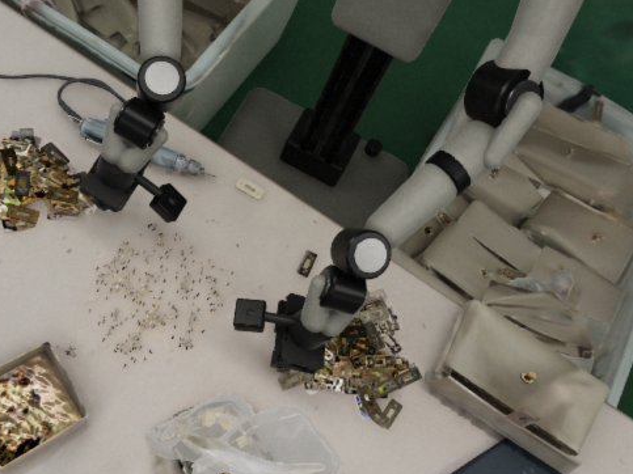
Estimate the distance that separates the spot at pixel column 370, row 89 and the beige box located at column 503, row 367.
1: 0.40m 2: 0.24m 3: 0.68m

3: 0.68m

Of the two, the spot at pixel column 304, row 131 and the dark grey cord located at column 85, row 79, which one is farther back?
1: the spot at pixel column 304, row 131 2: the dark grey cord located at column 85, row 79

1: the spot at pixel column 304, row 131

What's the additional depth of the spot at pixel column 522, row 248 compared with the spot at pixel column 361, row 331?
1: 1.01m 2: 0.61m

2: 0.61m

